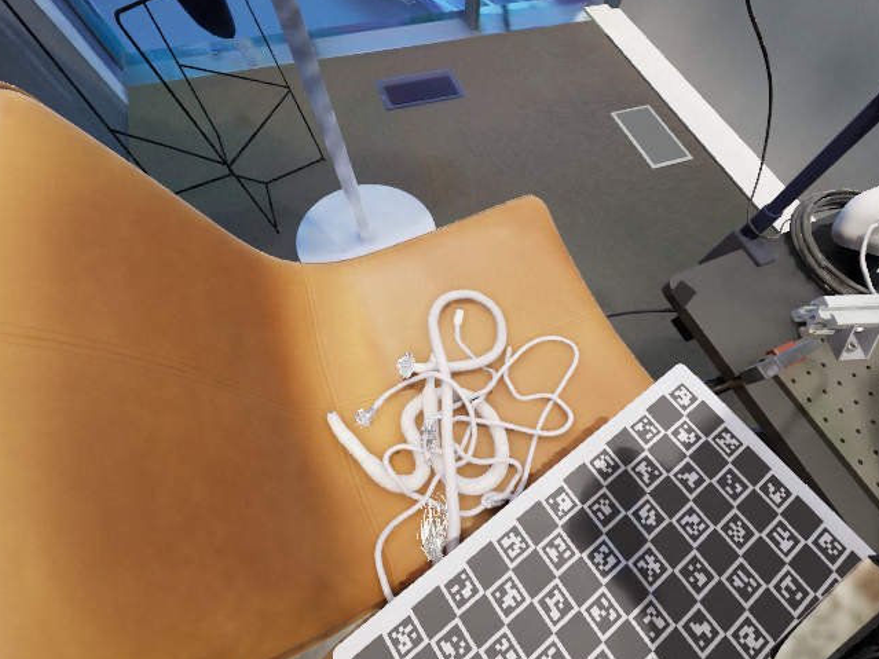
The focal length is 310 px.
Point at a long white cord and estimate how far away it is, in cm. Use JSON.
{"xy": [494, 501], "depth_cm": 34.5}
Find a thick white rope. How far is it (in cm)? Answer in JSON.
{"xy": [363, 457], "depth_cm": 34.5}
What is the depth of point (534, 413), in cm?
40.6
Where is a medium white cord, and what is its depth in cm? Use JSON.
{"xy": [361, 417], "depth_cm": 38.3}
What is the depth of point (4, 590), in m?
0.106
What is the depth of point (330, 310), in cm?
42.2
